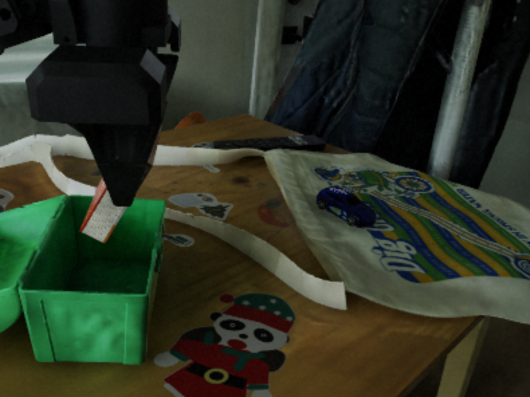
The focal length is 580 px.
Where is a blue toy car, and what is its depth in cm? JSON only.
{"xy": [352, 216], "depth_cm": 58.8}
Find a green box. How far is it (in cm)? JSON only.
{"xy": [97, 323], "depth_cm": 36.4}
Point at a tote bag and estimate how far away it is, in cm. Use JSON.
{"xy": [507, 252], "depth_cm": 57.2}
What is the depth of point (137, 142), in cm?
32.5
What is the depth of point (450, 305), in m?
0.48
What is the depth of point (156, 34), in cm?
32.2
